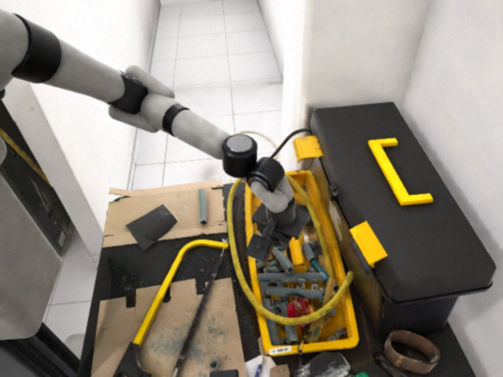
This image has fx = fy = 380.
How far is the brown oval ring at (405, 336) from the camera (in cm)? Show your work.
Actual span ~ 7.3 cm
Edges: (403, 369), (420, 335)
Span in the image = sqrt((420 - 403)**2 + (369 - 335)**2) = 38 px
Depth = focal length * actual span / span in the image = 380 * 7.3 / 38 = 73.0 cm
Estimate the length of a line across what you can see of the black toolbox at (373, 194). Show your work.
Actual span ~ 53.0 cm
Edges: (321, 108), (448, 318)
Span in the image = sqrt((448 - 321)**2 + (318 - 108)**2) = 245 px
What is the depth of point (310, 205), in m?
0.997
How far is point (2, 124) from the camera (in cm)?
145.2
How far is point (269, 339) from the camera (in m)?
0.754
